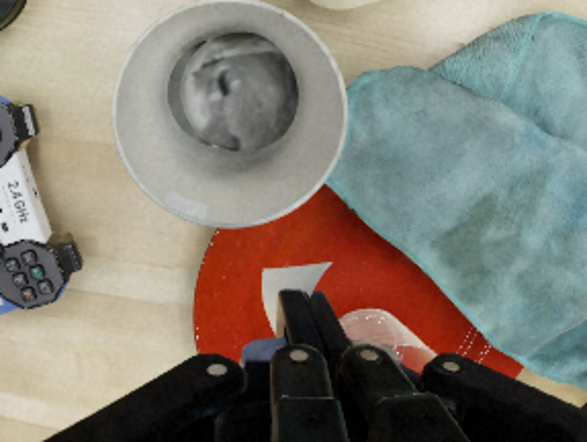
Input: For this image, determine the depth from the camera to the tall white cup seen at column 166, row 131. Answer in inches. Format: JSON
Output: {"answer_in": 12.6}
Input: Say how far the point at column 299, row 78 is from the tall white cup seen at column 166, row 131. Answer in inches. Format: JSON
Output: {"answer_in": 3.3}
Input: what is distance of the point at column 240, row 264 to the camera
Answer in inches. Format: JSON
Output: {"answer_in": 14.2}
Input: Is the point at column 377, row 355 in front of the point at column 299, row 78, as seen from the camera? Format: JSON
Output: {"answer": true}
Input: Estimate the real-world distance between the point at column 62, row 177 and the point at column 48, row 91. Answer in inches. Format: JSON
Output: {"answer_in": 2.2}
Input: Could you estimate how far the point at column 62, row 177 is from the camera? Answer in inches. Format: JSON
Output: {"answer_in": 13.6}
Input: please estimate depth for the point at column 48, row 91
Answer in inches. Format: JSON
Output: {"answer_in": 12.9}
